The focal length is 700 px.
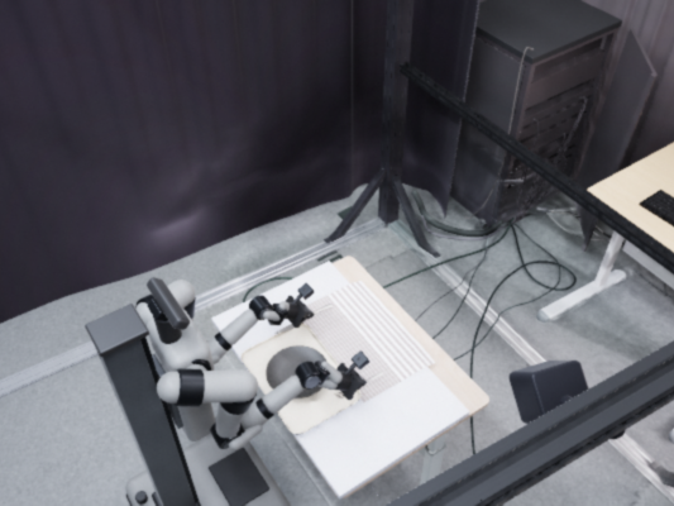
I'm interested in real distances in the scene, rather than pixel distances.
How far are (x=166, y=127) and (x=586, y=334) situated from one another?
2100 mm

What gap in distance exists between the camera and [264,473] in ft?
8.370

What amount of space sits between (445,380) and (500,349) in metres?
0.905

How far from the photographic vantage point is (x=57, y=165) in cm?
292.8

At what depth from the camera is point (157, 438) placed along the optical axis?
2007 millimetres

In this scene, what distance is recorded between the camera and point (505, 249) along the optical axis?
142.01 inches

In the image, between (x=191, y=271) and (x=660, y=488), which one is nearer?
(x=660, y=488)

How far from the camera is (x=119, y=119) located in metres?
2.902

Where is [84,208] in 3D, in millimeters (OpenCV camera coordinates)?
(-1136, -201, 3118)

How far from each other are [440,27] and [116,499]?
7.990ft

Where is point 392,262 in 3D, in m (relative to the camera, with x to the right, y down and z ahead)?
(0.281, 0.048, 3.549)

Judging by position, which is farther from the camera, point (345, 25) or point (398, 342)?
point (345, 25)

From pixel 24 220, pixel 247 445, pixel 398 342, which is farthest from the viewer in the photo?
pixel 24 220

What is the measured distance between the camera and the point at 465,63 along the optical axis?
3.133m

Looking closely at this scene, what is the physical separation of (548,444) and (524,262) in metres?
2.994

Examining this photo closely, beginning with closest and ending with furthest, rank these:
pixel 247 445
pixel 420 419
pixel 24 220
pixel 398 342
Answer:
pixel 420 419
pixel 398 342
pixel 247 445
pixel 24 220

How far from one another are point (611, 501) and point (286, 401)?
143.0 centimetres

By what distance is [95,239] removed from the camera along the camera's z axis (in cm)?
325.4

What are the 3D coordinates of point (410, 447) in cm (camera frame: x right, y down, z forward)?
(22.3, 59.2, 214.2)

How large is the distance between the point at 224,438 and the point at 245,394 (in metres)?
0.254

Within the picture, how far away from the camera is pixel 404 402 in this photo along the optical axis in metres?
2.254

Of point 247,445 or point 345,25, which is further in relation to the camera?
point 345,25

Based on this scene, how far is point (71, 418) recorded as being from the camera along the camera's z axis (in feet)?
9.594
